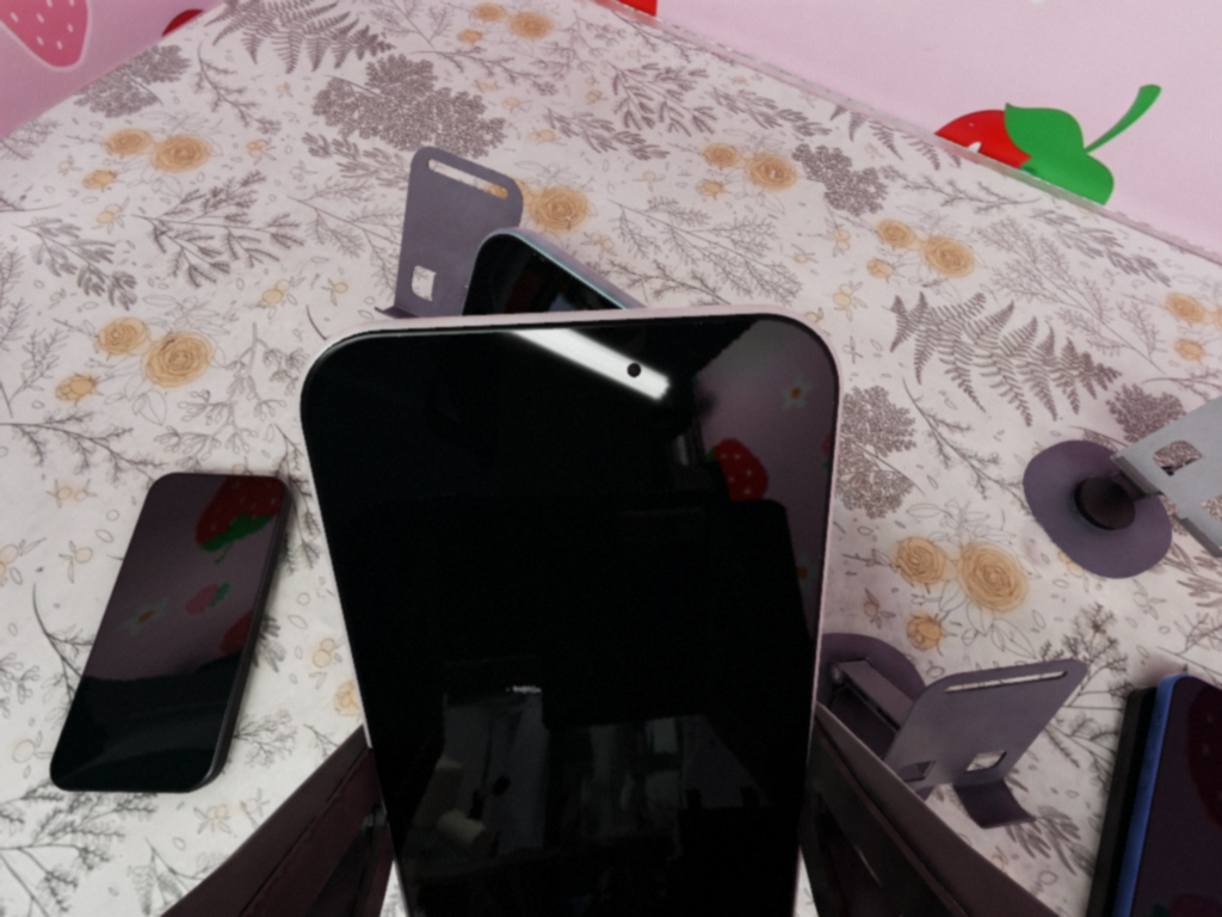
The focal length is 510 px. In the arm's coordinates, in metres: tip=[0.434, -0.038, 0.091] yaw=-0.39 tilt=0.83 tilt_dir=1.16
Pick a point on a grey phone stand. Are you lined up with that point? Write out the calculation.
Grey phone stand: at (1121, 514)
Where the gripper would land if it went straight down: (586, 693)
Offset right in the picture ≈ 0.313 m
Offset up in the picture ≈ 0.094 m
Picture right, in the arm's axes = (cos(yaw), sin(yaw)) = (cos(-0.39), sin(-0.39)) = (0.925, -0.380)
Picture up, in the arm's axes = (-sin(yaw), cos(yaw)) = (0.380, 0.925)
Move = offset right · picture right + offset up · picture up = 0.313 · (0.925, -0.380) + 0.094 · (0.380, 0.925) = (0.325, -0.032) m
Target = tip + move = (0.434, -0.038) + (0.325, -0.032) = (0.759, -0.070) m
Length of the move = √(0.325² + (-0.032)²) = 0.327 m
Lined up (within 0.02 m)? 0.327 ≥ 0.02, so no
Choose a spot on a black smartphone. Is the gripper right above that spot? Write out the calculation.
Black smartphone: at (1133, 721)
Where the gripper would land if it went straight down: (586, 693)
Offset right in the picture ≈ 0.276 m
Offset up in the picture ≈ -0.015 m
Picture right, in the arm's axes = (cos(yaw), sin(yaw)) = (cos(-0.39), sin(-0.39)) = (0.925, -0.380)
Picture up, in the arm's axes = (-sin(yaw), cos(yaw)) = (0.380, 0.925)
Move = offset right · picture right + offset up · picture up = 0.276 · (0.925, -0.380) + (-0.015) · (0.380, 0.925) = (0.250, -0.119) m
Target = tip + move = (0.434, -0.038) + (0.250, -0.119) = (0.684, -0.157) m
Length of the move = √(0.250² + (-0.119)²) = 0.277 m
Lined up (within 0.02 m)? 0.277 ≥ 0.02, so no
